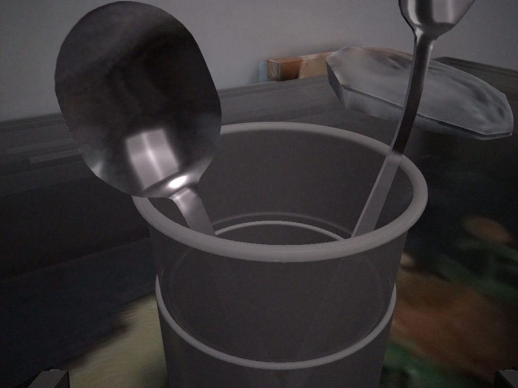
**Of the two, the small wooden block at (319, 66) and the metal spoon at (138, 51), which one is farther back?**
The small wooden block.

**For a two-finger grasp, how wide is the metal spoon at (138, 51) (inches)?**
1.3 inches.

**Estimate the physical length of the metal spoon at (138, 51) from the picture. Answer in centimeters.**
5.1 centimeters.

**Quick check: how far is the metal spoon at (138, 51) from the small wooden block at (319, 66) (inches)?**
24.9 inches.

